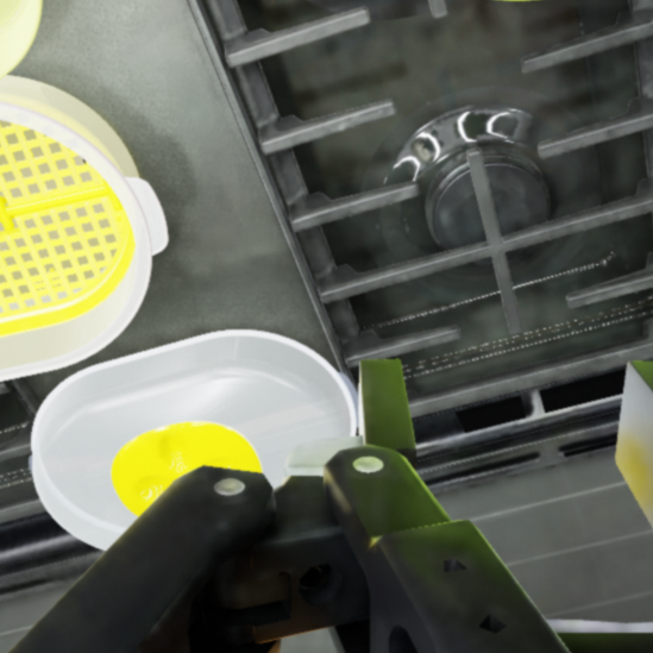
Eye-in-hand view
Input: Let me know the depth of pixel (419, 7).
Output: Approximately 57.5 centimetres.
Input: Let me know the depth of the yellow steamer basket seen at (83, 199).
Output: Approximately 55.1 centimetres.
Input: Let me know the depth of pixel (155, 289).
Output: Approximately 61.4 centimetres.
